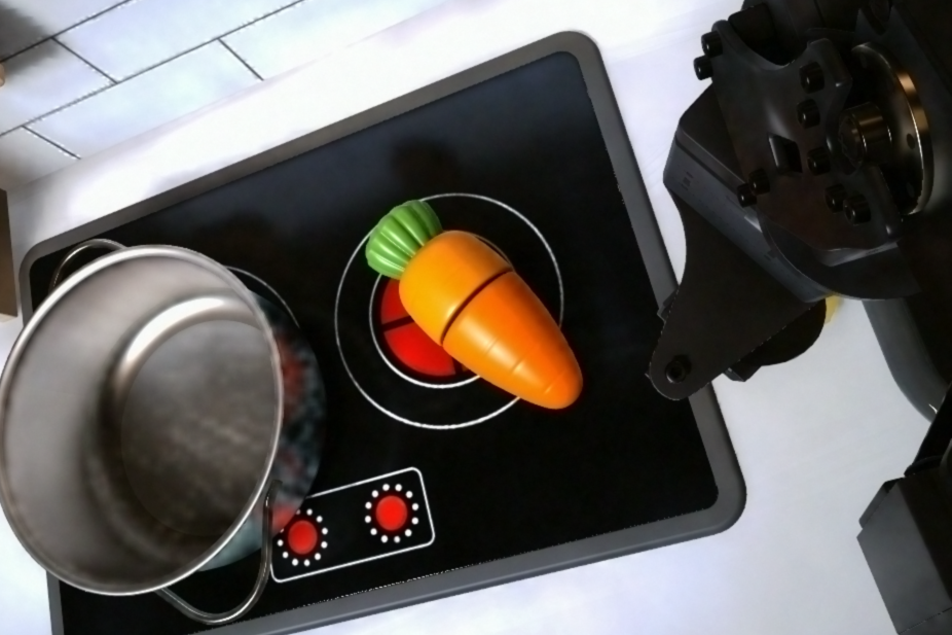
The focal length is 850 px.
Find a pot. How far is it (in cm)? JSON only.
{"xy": [97, 427], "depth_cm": 35.8}
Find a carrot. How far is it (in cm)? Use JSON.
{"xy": [539, 351], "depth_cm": 27.7}
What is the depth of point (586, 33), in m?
0.331
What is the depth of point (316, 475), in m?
0.326
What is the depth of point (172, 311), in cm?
35.9
